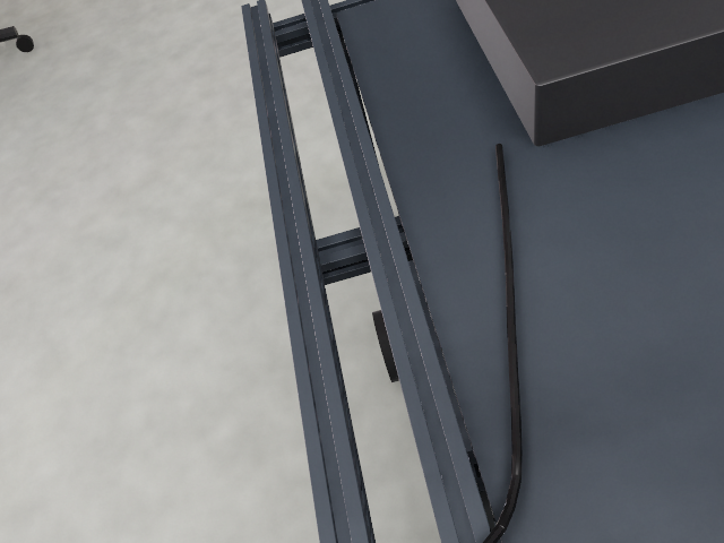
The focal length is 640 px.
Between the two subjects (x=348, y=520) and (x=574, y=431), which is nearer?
(x=348, y=520)

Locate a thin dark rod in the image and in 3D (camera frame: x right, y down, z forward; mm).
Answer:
(517, 420), at (103, 99, 421)

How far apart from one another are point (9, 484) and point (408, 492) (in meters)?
0.808

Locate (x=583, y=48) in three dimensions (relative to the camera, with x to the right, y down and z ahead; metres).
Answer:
(0.184, -0.186, 0.527)

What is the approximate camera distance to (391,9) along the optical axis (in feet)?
2.419

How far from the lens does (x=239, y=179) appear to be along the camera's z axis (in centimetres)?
165.4

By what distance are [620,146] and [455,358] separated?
0.246 metres

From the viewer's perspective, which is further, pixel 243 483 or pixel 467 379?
pixel 243 483

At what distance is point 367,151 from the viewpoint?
57.6 cm

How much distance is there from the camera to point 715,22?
512 mm

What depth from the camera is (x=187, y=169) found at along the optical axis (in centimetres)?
172.0

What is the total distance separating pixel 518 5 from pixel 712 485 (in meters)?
0.426

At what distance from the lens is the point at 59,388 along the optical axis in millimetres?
1387

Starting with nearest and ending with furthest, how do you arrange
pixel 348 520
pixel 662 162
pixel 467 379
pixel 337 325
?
pixel 348 520, pixel 467 379, pixel 662 162, pixel 337 325

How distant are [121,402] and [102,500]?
7.97 inches

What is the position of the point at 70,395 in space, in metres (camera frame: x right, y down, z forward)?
(-0.627, 0.267, 1.371)

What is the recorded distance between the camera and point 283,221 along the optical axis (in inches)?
21.54

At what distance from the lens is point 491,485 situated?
40.9 cm
